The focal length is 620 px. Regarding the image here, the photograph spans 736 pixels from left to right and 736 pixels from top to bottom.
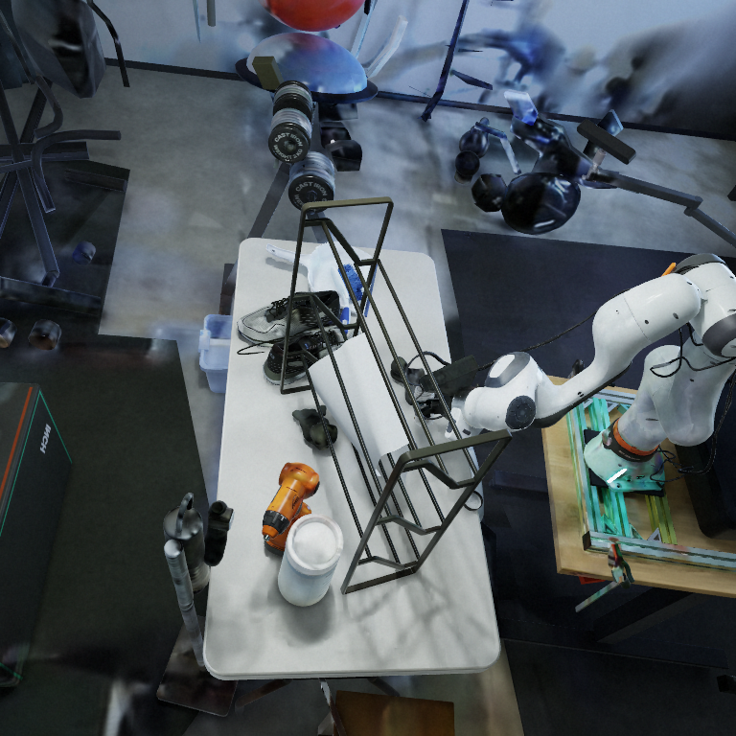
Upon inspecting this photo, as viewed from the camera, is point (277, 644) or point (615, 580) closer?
point (277, 644)

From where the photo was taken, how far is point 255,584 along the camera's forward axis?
129.2 cm

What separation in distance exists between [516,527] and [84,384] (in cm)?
179.1

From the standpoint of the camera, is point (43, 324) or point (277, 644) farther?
point (43, 324)

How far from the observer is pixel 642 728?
2064 mm

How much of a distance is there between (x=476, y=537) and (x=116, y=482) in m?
1.410

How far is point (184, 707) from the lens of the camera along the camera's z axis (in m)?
1.865

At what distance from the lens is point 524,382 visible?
123.4 cm

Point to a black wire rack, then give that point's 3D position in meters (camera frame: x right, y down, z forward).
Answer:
[505,434], at (0.197, 0.095, 0.887)

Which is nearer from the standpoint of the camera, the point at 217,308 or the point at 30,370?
the point at 30,370

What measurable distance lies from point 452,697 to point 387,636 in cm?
94.5

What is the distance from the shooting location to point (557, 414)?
129.1cm

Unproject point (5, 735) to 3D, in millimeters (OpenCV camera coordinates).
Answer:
(-1024, 1038, 1748)

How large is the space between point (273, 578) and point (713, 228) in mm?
1535

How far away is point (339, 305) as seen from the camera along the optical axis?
5.549ft

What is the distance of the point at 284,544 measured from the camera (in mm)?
1296

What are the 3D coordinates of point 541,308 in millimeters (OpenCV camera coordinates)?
(898, -309, 3197)

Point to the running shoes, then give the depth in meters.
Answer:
(273, 372), 1.563 meters

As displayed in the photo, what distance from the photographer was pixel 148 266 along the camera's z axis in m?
2.885
